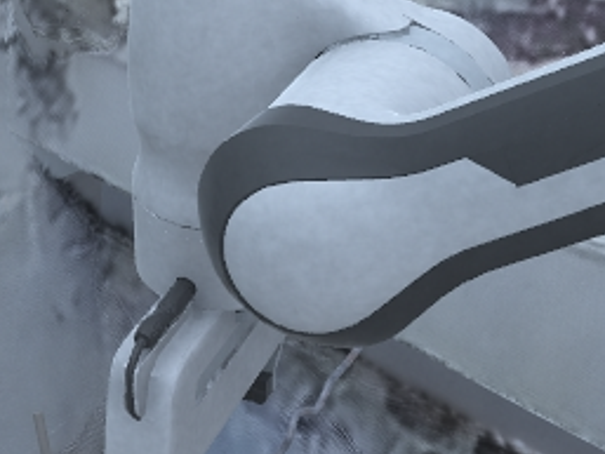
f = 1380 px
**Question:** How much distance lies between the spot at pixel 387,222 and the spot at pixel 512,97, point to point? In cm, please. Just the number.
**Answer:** 6.4

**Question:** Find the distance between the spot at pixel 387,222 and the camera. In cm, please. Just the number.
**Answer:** 50.1

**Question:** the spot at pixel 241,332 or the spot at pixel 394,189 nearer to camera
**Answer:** spot at pixel 394,189

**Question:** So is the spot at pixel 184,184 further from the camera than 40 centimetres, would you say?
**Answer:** Yes

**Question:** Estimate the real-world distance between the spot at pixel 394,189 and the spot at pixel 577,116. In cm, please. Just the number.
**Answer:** 7.1

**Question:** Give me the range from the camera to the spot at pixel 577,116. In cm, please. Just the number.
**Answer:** 46.9

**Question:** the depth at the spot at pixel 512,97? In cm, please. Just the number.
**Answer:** 47.8

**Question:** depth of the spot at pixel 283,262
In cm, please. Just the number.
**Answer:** 51.4

